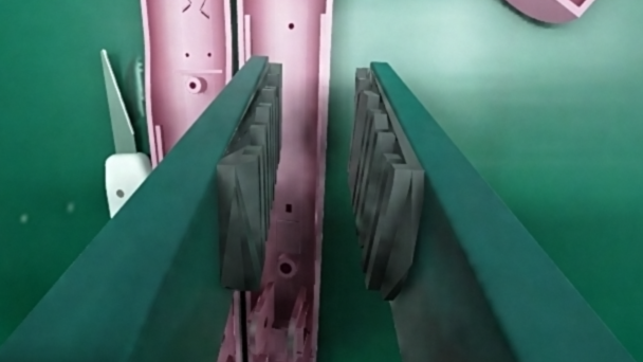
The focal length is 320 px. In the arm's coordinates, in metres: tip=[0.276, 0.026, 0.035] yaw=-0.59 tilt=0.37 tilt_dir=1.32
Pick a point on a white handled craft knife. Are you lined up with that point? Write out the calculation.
White handled craft knife: at (125, 178)
Spot straight below the gripper: (322, 103)
Gap right in the image ≈ -0.070 m
Gap up in the image ≈ -0.031 m
Image right, in the arm's axes = (cos(yaw), sin(yaw)) = (cos(-0.59), sin(-0.59)) = (0.831, -0.556)
Image up, in the arm's axes = (-sin(yaw), cos(yaw)) = (0.556, 0.831)
Move = gap right × image right + gap up × image up = -0.070 × (0.831, -0.556) + (-0.031) × (0.556, 0.831) = (-0.075, 0.013) m
Target = tip + move = (0.276, 0.026) + (-0.075, 0.013) = (0.201, 0.039) m
Distance to move = √((-0.075)² + 0.013²) = 0.076 m
Lined up (within 0.02 m)? 0.076 ≥ 0.02, so no
